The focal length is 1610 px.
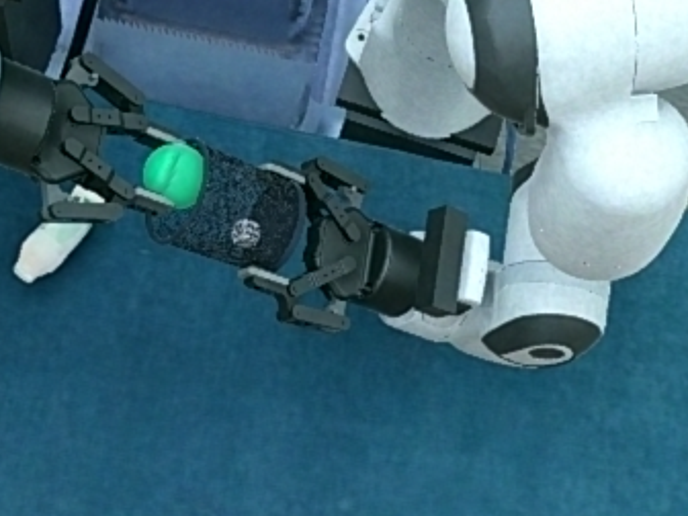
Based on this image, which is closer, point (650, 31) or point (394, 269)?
point (650, 31)

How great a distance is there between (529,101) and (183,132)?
66.5 cm

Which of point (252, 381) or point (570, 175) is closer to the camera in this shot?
point (570, 175)

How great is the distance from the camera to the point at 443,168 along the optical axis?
5.448ft

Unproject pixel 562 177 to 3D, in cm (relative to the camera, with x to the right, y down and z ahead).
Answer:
(14.6, -5.4, 107.9)

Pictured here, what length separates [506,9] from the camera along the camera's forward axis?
1.008 m

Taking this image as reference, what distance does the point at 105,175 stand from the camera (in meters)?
1.232

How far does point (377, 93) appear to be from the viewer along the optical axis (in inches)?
64.69

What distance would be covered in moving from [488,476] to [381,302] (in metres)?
0.280

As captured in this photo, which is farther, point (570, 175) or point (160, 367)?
point (160, 367)

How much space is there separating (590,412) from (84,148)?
2.059ft

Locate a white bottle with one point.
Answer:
(37, 246)

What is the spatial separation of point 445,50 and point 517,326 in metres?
0.286

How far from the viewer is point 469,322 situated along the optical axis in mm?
1416

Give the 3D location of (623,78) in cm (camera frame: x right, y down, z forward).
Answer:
(18.0, -11.5, 103.2)

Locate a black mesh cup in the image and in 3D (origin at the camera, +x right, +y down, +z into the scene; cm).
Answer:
(283, 220), at (-5.0, -3.1, 133.9)

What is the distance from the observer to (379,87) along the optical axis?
1.635m

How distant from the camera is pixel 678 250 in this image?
1.667 metres

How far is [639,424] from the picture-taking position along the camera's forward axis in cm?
160.5
